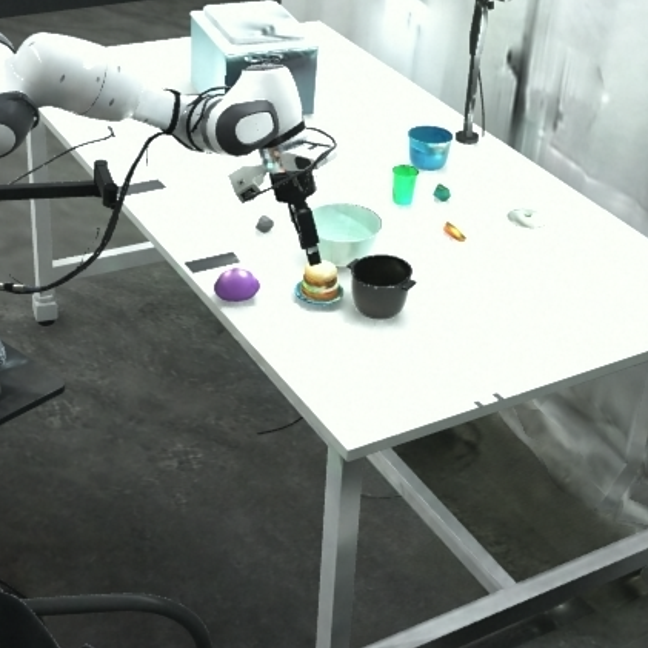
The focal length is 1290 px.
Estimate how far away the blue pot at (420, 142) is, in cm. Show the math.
Real size: about 10.0 cm
Edges: (408, 147), (450, 147)
Size in pixels = 450 - 408 = 42 px
Depth = focal length * real size / size in pixels = 1290 * 10.0 / 42 = 307.1 cm
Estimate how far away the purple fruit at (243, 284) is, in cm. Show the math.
Real size: about 8.5 cm
Edges: (214, 284), (260, 284)
Size in pixels = 260 - 214 = 46 px
Depth = focal length * real size / size in pixels = 1290 * 8.5 / 46 = 238.4 cm
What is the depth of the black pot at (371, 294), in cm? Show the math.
Real size: about 12.3 cm
Edges: (351, 291), (415, 280)
Size in pixels = sqrt((415 - 351)^2 + (291 - 280)^2) = 65 px
Depth = focal length * real size / size in pixels = 1290 * 12.3 / 65 = 244.1 cm
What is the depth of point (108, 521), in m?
3.009
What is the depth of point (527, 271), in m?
2.648
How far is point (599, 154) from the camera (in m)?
3.100
